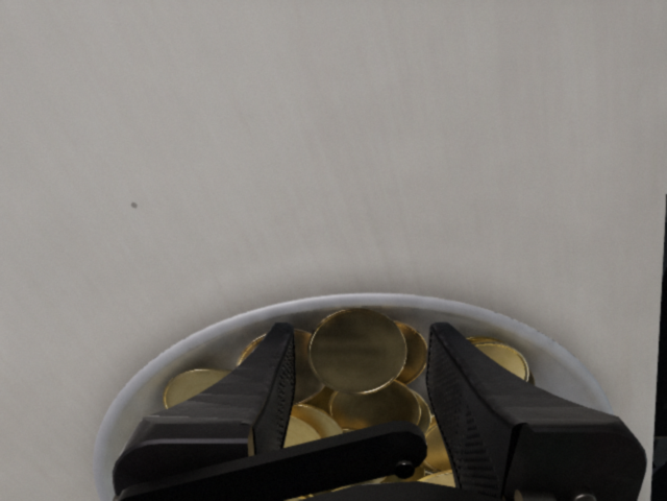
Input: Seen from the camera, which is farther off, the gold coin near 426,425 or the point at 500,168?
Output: the gold coin near 426,425
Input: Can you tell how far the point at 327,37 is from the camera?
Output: approximately 11.8 cm
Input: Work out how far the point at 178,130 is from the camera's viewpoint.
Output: approximately 12.9 cm
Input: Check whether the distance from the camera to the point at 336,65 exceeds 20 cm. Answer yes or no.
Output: no
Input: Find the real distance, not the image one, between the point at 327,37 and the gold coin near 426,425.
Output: approximately 13.8 cm
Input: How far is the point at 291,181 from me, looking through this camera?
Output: approximately 13.8 cm
